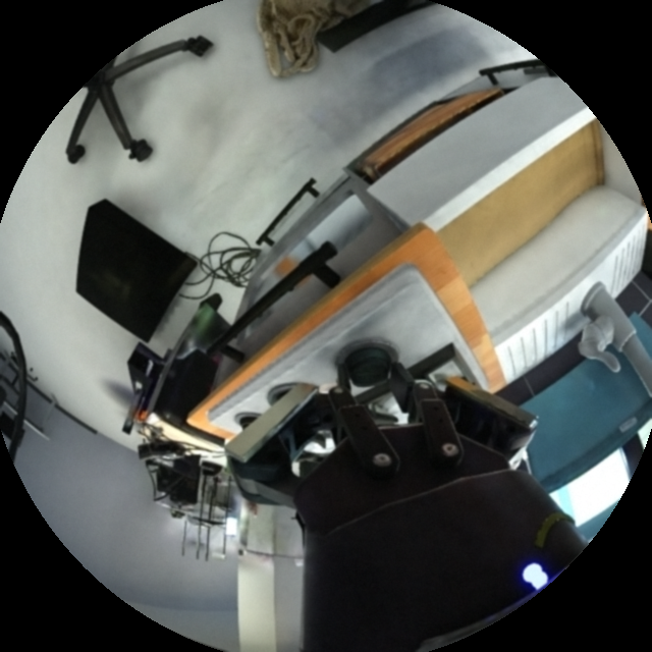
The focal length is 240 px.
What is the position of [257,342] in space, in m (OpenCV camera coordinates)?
(-0.086, 0.021, 0.286)

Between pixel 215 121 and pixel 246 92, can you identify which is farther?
pixel 215 121

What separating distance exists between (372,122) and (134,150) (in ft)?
2.219

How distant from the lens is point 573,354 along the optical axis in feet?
0.629

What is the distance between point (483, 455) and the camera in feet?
0.219

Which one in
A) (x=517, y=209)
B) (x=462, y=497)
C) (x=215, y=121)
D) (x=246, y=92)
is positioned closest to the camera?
(x=462, y=497)

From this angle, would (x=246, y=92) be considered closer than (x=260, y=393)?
No

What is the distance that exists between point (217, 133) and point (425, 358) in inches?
28.41

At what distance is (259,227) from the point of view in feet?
2.163

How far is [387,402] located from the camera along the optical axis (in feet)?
0.726

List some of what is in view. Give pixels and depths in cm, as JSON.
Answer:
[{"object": "tap lever", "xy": [590, 348], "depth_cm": 13.0}, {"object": "stool", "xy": [142, 149], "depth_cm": 38.7}, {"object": "stove knob", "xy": [375, 365], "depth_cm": 15.7}, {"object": "beige cloth", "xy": [310, 60], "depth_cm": 31.2}, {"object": "oven drawer", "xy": [316, 195], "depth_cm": 45.3}]

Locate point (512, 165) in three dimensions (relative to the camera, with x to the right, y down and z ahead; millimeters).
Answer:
(123, -105, 94)

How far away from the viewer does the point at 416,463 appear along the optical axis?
0.070m

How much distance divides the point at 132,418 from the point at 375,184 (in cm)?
98.4

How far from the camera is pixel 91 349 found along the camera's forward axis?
1032 mm

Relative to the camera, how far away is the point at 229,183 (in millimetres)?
555

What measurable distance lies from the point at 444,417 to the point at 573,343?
31.3 centimetres

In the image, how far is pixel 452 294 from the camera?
152mm
